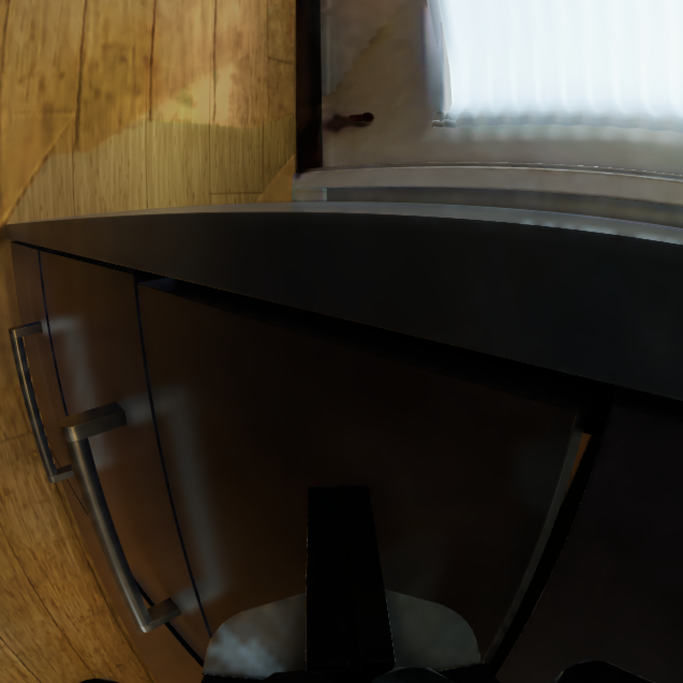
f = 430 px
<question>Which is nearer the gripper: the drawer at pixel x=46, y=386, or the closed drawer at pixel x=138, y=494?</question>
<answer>the closed drawer</answer>
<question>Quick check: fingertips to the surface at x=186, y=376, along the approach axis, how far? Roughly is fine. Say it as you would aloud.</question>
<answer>seven centimetres</answer>
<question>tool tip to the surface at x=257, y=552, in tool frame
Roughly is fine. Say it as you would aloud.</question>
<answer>left: two centimetres; down: six centimetres; forward: four centimetres</answer>
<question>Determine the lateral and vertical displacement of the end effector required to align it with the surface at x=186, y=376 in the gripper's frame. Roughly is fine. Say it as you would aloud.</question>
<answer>left: five centimetres; up: zero centimetres</answer>
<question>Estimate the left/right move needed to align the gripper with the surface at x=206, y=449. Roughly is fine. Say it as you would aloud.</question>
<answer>left: four centimetres</answer>
